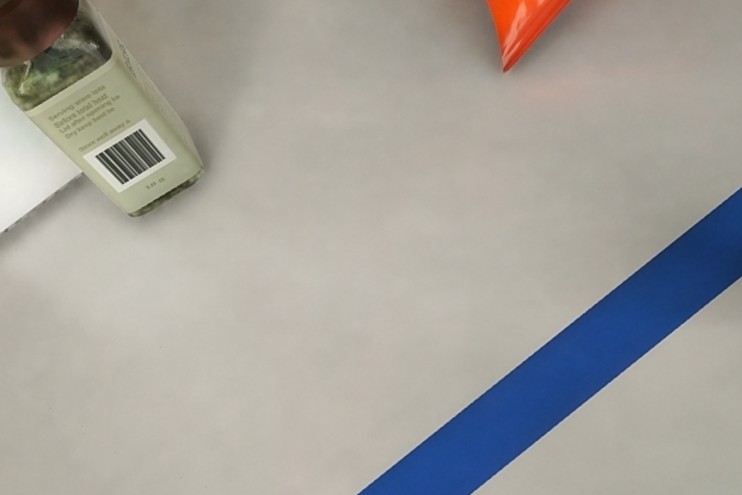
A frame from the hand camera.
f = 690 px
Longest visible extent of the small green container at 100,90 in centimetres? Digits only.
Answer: 8.4
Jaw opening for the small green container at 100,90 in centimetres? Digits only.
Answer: 5.1
